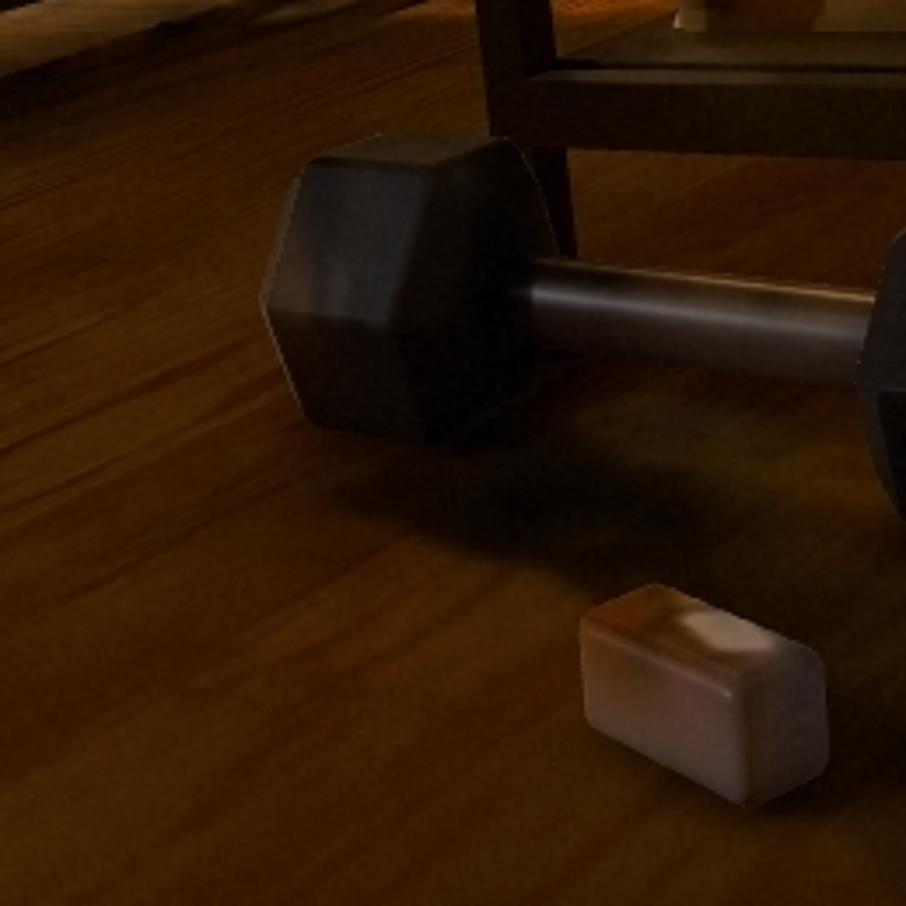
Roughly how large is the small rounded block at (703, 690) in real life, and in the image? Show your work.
Actual size ≈ 5.5 cm
Endpoints: (580, 629), (828, 753)
Size in the image = √((828 − 580)² + (753 − 629)²) = 277 px
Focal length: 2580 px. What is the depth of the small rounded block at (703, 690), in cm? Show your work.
Distance from the camera = focal length × actual size ÷ size in the image = 2580 × 5.5 ÷ 277 = 51.2 cm
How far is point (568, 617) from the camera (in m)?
0.582
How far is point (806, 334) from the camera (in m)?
0.625
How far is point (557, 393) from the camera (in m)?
0.742
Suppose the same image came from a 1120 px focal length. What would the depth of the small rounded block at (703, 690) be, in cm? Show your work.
Distance from the camera = focal length × actual size ÷ size in the image = 1120 × 5.5 ÷ 277 = 22.2 cm
